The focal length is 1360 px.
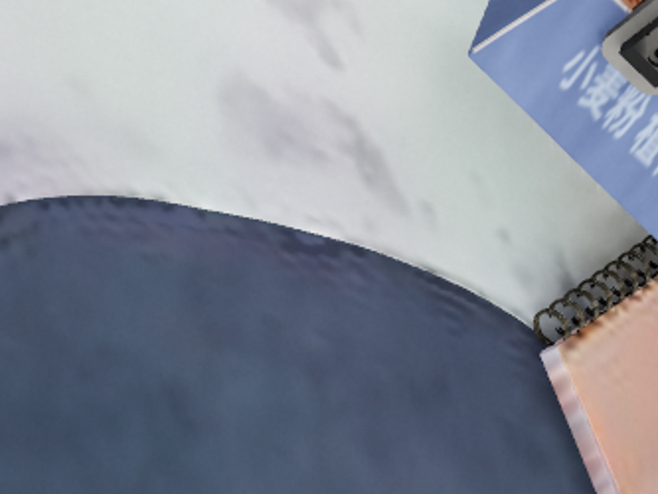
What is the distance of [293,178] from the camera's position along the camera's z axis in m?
0.390

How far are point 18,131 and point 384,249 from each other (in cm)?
11.4

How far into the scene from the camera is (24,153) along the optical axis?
0.343 meters

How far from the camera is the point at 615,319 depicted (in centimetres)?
43.7

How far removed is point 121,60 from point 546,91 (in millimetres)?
118

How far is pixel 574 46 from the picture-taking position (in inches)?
14.46

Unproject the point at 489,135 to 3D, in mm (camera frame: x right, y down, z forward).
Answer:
(53, -37, 445)

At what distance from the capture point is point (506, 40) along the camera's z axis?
0.374 meters

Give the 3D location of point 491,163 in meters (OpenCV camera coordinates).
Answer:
(0.053, -0.027, 0.441)

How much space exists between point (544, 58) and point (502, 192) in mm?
75

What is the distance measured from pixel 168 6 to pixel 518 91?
0.102m

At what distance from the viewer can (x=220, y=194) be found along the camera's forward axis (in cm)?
37.4

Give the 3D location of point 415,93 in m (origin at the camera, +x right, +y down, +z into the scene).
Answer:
(0.028, -0.049, 0.432)

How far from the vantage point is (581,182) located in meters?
0.465

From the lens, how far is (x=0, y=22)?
352 millimetres

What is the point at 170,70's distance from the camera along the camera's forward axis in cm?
37.8
